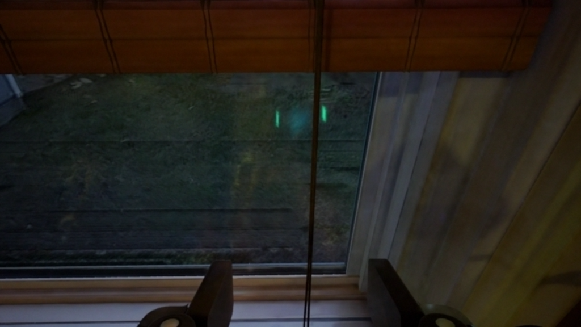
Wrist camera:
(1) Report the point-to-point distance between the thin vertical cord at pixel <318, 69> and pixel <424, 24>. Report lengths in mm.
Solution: About 81 millimetres
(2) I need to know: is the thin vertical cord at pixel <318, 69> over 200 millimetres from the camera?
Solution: Nope
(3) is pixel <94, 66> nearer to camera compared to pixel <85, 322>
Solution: Yep
